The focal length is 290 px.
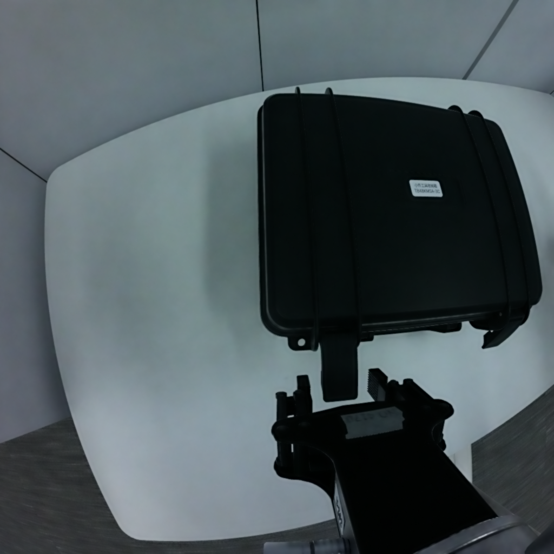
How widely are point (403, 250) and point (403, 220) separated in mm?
24

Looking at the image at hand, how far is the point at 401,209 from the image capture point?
0.201 metres

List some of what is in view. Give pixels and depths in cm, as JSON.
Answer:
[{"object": "black box", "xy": [422, 228], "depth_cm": 19.9}]

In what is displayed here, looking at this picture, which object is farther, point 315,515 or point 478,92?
point 478,92

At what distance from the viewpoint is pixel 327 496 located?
0.916ft

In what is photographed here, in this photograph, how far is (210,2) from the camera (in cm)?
21.0

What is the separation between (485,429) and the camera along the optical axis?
288 millimetres

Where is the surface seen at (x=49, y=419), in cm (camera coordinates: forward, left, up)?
(28.2, 32.4, -20.3)

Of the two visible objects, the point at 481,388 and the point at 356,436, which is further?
the point at 481,388

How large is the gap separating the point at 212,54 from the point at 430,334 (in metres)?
0.450

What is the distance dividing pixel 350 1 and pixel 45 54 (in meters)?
0.372

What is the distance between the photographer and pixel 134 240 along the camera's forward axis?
0.331 m

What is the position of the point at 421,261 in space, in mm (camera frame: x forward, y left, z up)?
(195, -107, 12)

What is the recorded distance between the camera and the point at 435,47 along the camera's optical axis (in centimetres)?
31.5

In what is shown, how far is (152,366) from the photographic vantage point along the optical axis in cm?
30.7

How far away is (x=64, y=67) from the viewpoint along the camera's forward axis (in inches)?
8.29

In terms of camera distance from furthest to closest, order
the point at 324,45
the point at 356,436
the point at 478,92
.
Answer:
the point at 478,92 → the point at 324,45 → the point at 356,436

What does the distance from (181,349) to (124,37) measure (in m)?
0.377
